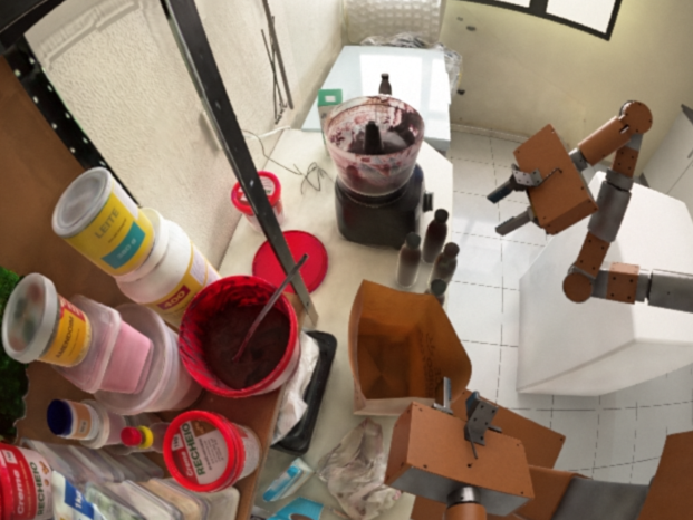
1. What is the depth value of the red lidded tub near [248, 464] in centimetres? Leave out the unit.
40.8
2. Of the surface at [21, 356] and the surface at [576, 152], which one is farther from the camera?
surface at [576, 152]
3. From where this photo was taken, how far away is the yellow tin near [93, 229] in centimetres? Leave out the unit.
28.2
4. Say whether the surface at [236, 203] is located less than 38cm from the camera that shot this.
nope
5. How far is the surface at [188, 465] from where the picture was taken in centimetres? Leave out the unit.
35.8
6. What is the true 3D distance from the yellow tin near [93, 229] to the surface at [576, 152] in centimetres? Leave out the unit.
64.4
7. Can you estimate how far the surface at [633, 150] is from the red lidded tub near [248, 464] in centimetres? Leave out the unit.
75.7
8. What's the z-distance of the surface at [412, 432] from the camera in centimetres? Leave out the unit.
26.8
